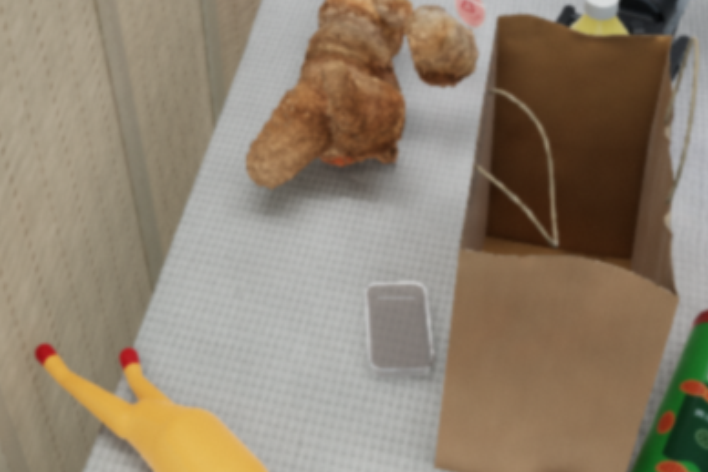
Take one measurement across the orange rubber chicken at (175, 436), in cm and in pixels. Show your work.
Physical size ≈ 6.3 cm
Endpoints: (147, 462), (205, 410)
Size in pixels = sqrt((205 - 147)^2 + (462 - 410)^2) = 78 px
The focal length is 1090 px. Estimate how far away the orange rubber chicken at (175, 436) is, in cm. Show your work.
Distance from the camera = focal length * physical size / size in pixels = 1090 * 6.3 / 78 = 88.0 cm
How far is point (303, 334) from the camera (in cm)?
104.3
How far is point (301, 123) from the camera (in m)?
1.099
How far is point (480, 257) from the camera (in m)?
0.751
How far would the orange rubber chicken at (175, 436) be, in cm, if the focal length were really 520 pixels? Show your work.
Distance from the camera = focal length * physical size / size in pixels = 520 * 6.3 / 78 = 42.0 cm
